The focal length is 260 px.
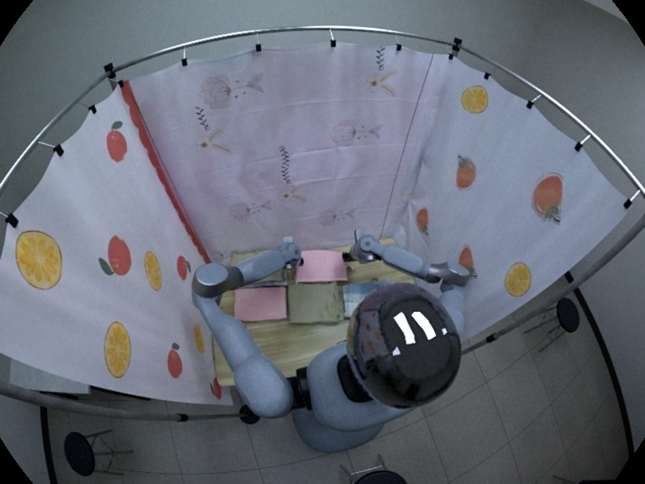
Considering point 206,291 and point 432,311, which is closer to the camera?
point 432,311

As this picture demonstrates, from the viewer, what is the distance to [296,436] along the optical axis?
1385mm

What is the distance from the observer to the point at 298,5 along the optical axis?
4.138ft

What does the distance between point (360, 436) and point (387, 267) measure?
3.294ft

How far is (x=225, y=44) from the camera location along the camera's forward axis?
135.4 cm

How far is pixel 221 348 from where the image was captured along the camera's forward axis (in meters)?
0.547

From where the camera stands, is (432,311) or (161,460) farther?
(161,460)

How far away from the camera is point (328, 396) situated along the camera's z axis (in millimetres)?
444

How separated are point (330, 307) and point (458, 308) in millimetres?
604

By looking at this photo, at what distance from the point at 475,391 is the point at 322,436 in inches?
48.50

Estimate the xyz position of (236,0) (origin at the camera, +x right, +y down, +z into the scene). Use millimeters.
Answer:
(-565, -1586, 1114)

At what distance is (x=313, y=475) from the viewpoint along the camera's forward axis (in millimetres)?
1219

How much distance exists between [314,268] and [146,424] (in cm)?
178.2

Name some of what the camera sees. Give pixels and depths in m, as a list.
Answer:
- pink scarf [272,308]: 1.138 m
- olive green scarf [322,297]: 1.168 m

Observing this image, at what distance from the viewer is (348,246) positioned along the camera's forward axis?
1.391m

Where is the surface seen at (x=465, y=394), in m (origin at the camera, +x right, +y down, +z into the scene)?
(1.088, 1.158, 1.529)

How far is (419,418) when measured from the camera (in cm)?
144.9

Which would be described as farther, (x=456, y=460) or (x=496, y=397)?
(x=496, y=397)
